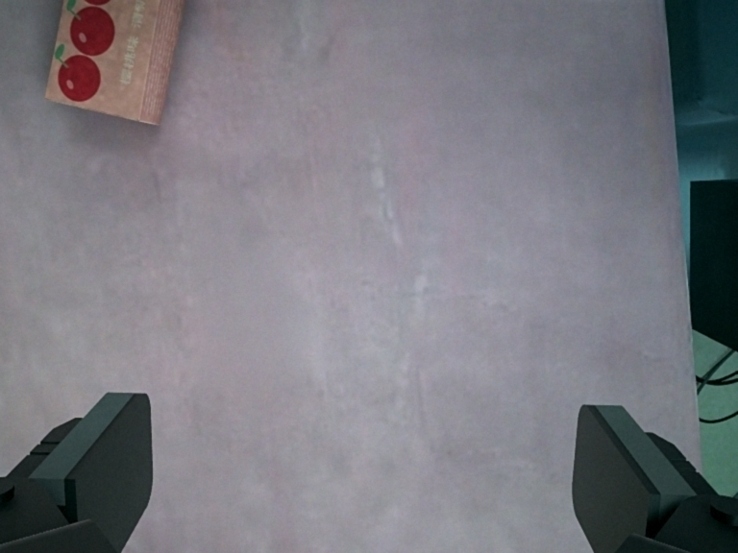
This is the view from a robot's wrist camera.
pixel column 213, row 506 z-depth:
17 inches
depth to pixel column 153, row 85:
15 inches
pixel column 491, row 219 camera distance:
17 inches
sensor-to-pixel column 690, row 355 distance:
17 inches
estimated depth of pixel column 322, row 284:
17 inches
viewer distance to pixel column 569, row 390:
17 inches
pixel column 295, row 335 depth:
17 inches
